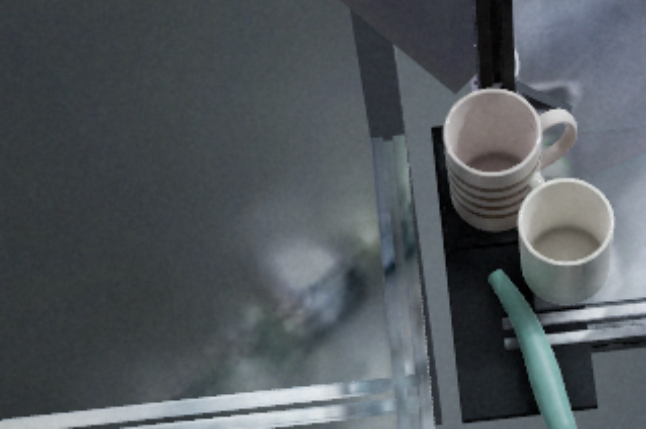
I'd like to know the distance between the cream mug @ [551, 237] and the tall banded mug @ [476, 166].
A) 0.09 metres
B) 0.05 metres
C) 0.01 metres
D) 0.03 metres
A
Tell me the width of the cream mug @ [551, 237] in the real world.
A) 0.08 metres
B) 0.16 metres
A
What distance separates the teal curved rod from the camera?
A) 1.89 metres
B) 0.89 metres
A
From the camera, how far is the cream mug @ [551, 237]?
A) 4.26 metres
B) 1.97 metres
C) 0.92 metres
B
